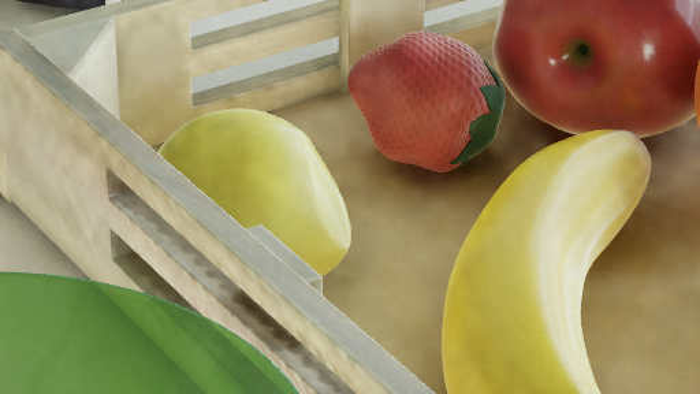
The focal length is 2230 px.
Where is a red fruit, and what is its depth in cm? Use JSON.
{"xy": [440, 122], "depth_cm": 68.1}
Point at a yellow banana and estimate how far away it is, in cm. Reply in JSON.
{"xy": [584, 201], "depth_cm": 62.5}
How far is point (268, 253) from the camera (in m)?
0.568
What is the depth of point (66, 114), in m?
0.636
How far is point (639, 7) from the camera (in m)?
0.685
